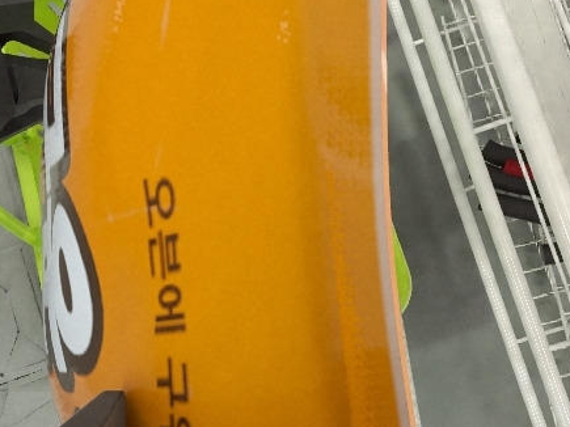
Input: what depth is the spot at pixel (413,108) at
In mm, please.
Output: Roughly 1036 mm from the viewpoint.
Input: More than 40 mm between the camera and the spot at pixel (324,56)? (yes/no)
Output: Yes.
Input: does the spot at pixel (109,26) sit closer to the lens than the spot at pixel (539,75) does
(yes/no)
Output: Yes.
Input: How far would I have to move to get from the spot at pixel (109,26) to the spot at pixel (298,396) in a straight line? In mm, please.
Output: About 53 mm apart.
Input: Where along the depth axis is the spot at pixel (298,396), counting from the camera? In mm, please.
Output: It's 93 mm away.
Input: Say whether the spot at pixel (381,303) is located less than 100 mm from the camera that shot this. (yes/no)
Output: Yes.
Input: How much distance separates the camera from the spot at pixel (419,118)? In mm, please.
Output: The spot at pixel (419,118) sits about 1033 mm away.
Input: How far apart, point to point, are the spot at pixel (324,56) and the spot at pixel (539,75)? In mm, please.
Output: Approximately 581 mm.
